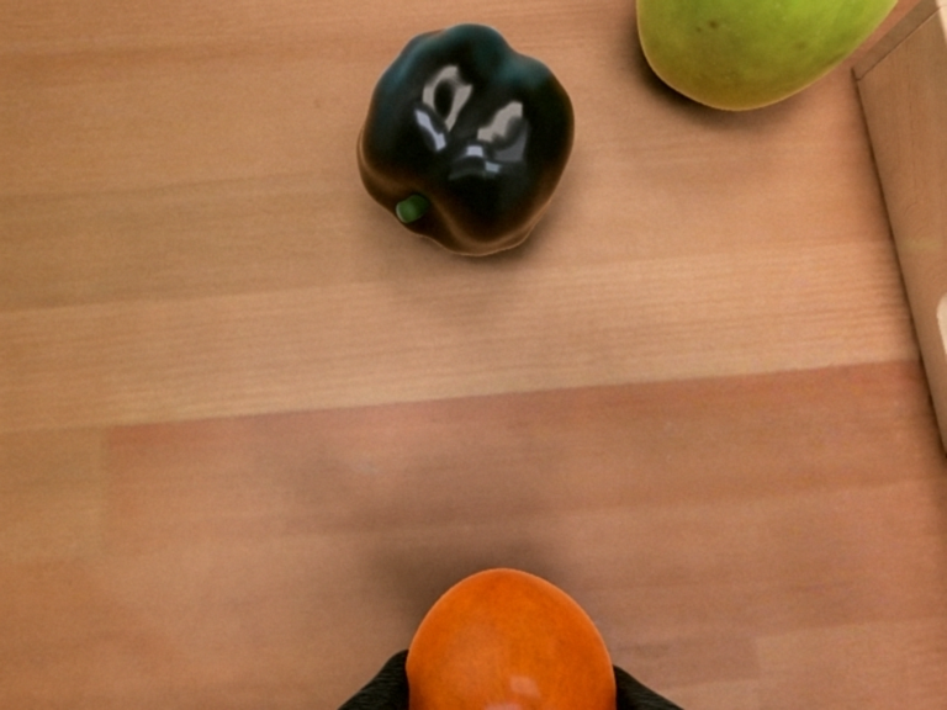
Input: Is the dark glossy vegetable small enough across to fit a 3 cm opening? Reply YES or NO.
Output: NO
